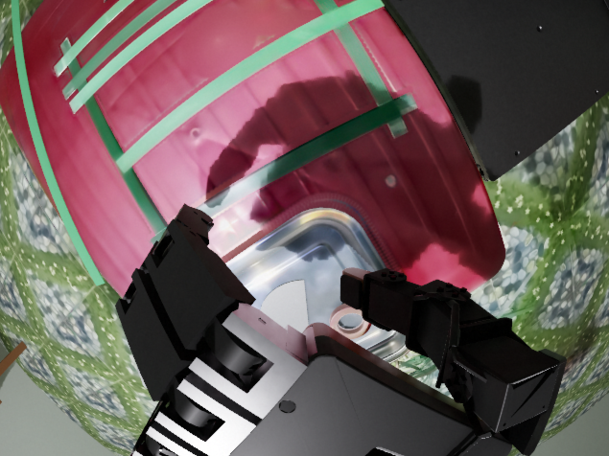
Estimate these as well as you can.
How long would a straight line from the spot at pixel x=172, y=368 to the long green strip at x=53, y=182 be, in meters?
approximately 0.321 m
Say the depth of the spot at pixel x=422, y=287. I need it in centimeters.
approximately 15.4 cm
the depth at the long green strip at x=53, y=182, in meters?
approximately 0.252 m
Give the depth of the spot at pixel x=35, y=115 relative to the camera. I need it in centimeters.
approximately 22.4 cm
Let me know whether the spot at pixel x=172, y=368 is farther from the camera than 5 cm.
yes
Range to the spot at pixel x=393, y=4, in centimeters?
approximately 26.0 cm
